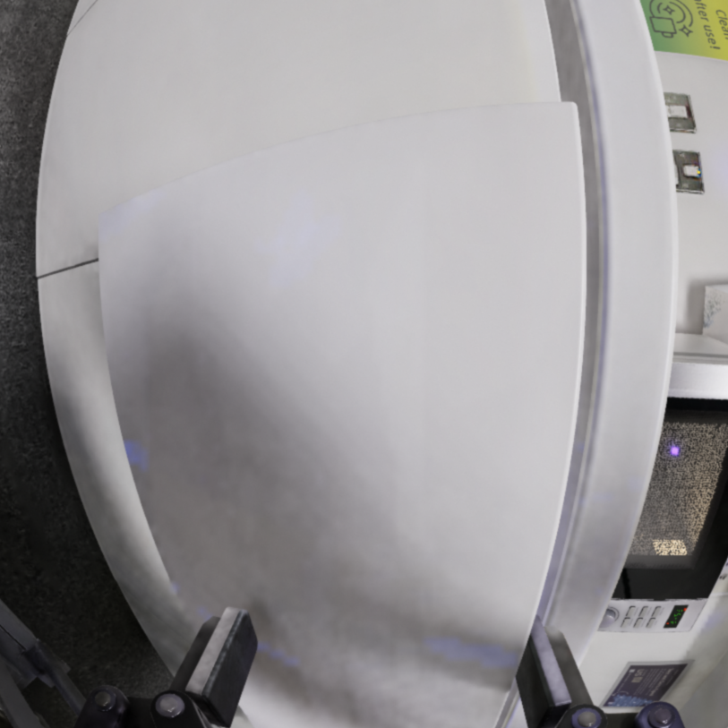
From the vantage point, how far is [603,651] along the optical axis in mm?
738

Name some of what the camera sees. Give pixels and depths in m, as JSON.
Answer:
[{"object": "white drawer", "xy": [334, 400], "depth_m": 0.086}]

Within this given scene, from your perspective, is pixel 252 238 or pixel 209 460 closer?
pixel 252 238

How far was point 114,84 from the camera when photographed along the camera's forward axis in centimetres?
29.0

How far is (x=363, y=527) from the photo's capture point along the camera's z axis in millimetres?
92

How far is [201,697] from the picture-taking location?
0.228 feet

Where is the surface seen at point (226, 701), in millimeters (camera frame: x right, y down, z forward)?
(-42, 97, 78)

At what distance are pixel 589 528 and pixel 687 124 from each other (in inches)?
29.79

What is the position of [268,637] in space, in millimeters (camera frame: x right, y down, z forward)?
(-43, 116, 134)

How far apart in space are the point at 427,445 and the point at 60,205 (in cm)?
57.5

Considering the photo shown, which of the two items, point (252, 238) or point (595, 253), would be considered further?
point (595, 253)

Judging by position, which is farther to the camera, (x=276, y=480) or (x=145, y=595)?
(x=145, y=595)

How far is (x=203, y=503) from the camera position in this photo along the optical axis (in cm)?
12.5

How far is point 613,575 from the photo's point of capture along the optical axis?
0.527ft

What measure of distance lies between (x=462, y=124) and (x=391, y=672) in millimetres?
157

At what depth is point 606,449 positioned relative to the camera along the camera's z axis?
0.501ft

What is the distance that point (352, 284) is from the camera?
7.8cm

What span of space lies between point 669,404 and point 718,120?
0.599 meters
